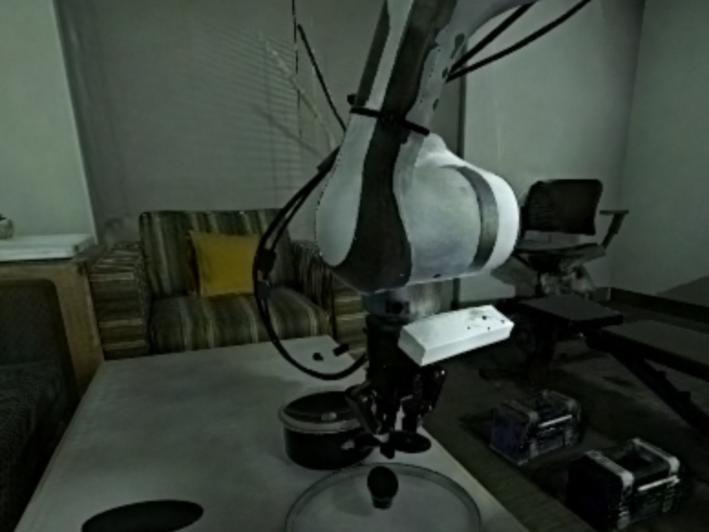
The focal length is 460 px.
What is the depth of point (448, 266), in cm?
37.4
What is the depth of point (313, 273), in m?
1.90
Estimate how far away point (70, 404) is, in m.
1.27
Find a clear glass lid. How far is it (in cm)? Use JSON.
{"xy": [423, 512], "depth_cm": 53.0}
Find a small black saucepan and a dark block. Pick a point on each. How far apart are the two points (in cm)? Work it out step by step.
Small black saucepan: at (328, 450), depth ~ 64.3 cm
Dark block: at (510, 436), depth ~ 148.9 cm
Gap in the image plane ~ 47.1 cm
Depth gap = 148.9 - 64.3 = 84.6 cm
Total distance = sqrt(gap in the image plane**2 + depth gap**2) = sqrt(47.1**2 + 84.6**2) = 96.8 cm
